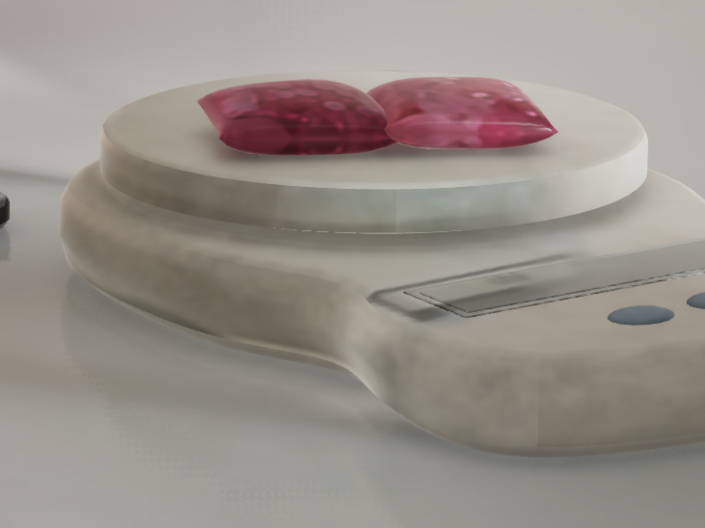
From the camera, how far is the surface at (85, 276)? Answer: 69.5 cm
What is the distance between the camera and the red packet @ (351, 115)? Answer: 67.7 cm
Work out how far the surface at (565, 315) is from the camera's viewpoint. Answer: 59.9 cm
